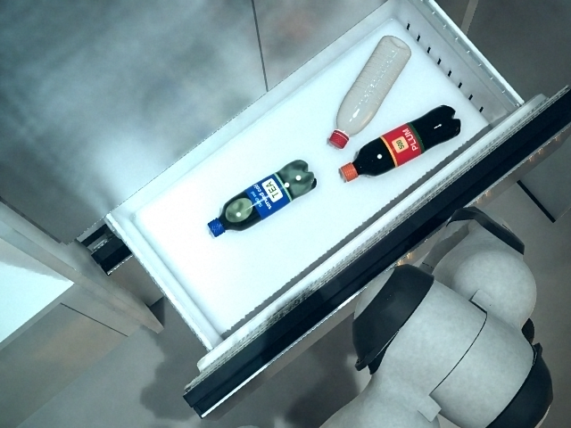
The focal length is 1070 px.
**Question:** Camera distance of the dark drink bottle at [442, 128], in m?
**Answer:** 1.89

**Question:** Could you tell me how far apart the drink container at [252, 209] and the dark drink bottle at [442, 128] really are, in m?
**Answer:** 0.36

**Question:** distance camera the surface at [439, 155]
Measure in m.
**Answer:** 1.94

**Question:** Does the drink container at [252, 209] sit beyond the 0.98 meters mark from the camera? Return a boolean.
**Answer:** True

